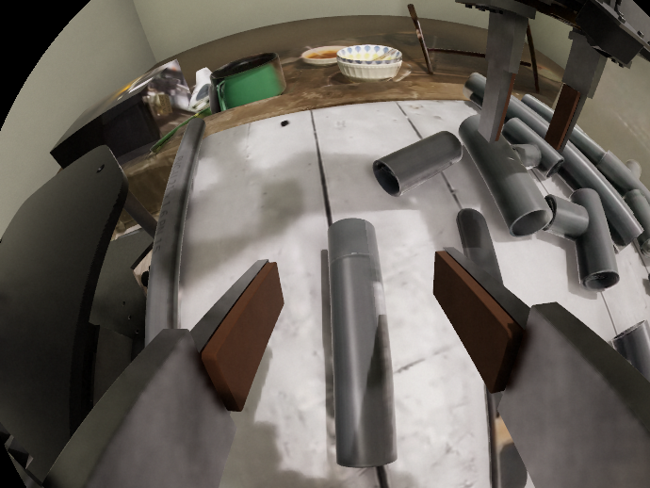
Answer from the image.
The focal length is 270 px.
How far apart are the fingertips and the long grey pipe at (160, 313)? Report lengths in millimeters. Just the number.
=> 119
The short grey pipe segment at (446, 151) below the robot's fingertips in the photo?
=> no
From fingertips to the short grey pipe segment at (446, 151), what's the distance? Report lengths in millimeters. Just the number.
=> 136
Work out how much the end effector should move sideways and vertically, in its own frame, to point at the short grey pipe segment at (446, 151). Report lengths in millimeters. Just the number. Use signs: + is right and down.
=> [66, -49]
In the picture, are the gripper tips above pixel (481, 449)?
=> yes
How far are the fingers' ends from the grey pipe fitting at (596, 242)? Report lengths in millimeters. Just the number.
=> 168
